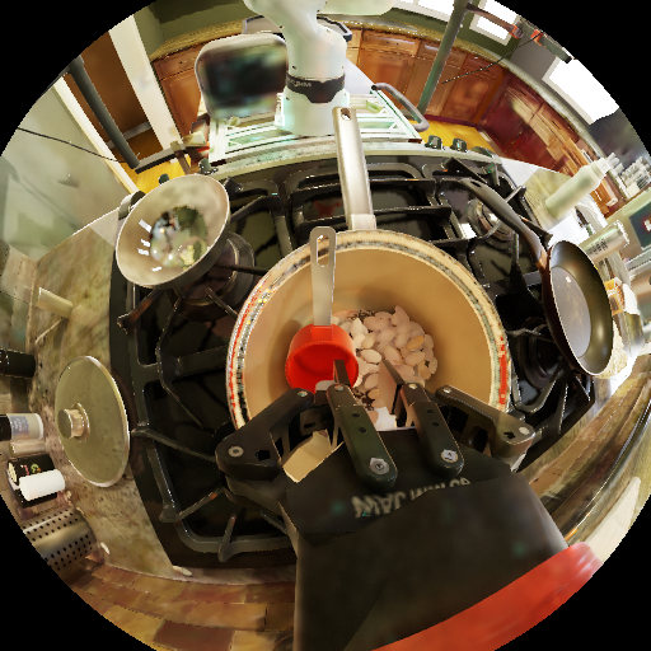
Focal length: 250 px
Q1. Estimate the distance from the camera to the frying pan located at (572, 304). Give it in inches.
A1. 10.0

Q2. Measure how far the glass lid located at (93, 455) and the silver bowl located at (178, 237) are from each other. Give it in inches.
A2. 12.3

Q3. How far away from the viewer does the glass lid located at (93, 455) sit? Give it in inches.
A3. 8.0

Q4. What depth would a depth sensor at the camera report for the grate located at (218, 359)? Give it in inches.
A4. 9.6

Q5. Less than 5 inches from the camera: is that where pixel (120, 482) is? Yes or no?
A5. no

